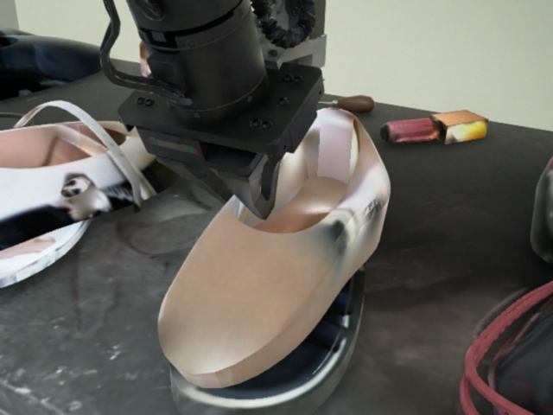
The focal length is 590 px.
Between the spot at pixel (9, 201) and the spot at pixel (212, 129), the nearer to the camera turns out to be the spot at pixel (212, 129).
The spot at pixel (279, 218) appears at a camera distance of 0.408 m.
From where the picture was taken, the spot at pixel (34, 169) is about 0.378 m away.
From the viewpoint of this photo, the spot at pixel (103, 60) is 0.247 m away.
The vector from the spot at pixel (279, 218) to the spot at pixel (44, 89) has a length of 0.477 m.
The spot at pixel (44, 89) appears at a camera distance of 0.748 m.
